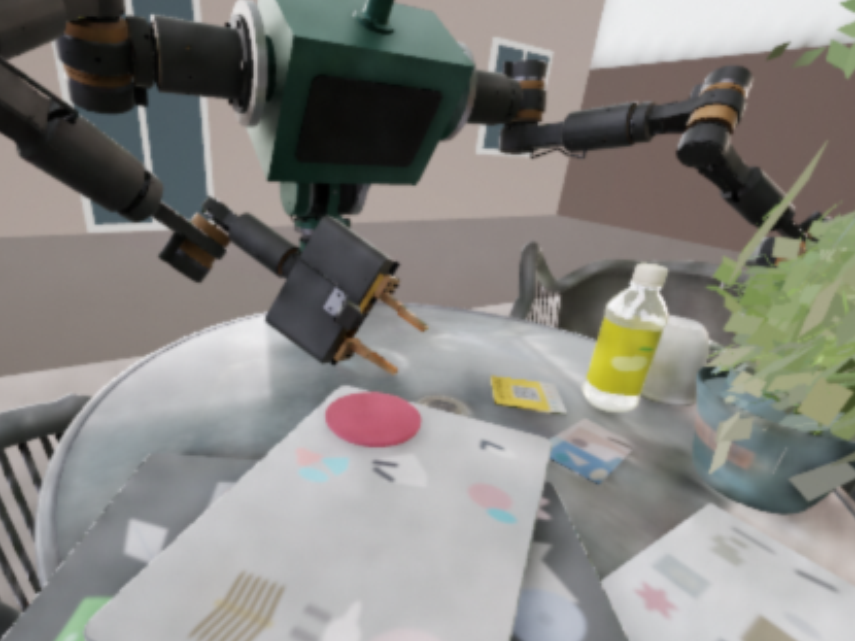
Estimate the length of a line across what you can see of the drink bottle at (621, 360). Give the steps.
True size ≈ 15.1 cm
Edges: (605, 410), (646, 286)
Apparent size = sqrt((646 - 605)^2 + (410 - 286)^2) = 131 px
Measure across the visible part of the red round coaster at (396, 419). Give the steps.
True size ≈ 9.0 cm
Edges: (325, 419), (422, 419)
Apparent size = 422 - 325 = 97 px
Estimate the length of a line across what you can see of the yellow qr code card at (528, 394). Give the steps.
True size ≈ 8.8 cm
Edges: (492, 390), (562, 399)
Apparent size = sqrt((562 - 492)^2 + (399 - 390)^2) = 71 px
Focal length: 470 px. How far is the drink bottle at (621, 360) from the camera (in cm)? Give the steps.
Depth = focal length * true size / apparent size = 470 * 15.1 / 131 = 54.2 cm
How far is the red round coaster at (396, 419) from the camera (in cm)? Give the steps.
Depth = focal length * true size / apparent size = 470 * 9.0 / 97 = 43.6 cm
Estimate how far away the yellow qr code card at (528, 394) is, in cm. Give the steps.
Depth = focal length * true size / apparent size = 470 * 8.8 / 71 = 58.3 cm
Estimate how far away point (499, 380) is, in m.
0.63
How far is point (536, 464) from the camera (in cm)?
39.4
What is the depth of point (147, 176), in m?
0.49
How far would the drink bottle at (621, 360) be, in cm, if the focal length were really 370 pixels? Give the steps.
Depth = focal length * true size / apparent size = 370 * 15.1 / 131 = 42.6 cm
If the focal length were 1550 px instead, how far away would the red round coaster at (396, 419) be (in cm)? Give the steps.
Depth = focal length * true size / apparent size = 1550 * 9.0 / 97 = 143.8 cm
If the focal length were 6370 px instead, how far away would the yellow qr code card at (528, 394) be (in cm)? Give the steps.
Depth = focal length * true size / apparent size = 6370 * 8.8 / 71 = 789.5 cm
